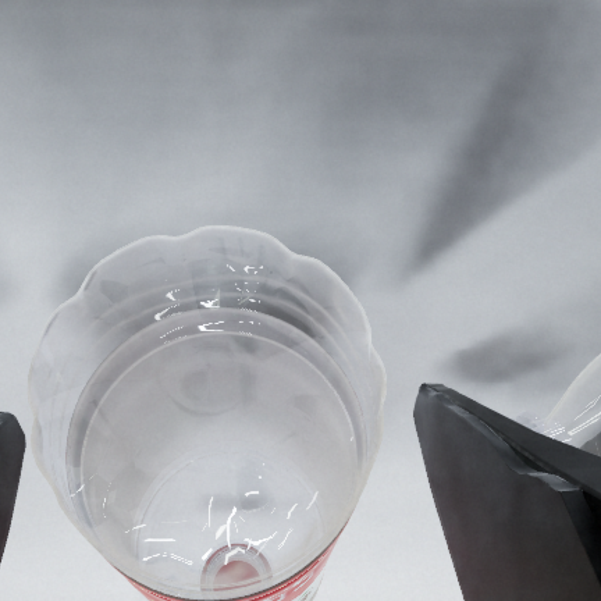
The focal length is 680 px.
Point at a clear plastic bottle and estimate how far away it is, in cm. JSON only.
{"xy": [227, 416], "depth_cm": 11.3}
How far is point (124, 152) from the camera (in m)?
0.117
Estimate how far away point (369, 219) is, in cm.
13.7
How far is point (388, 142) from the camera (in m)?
0.118
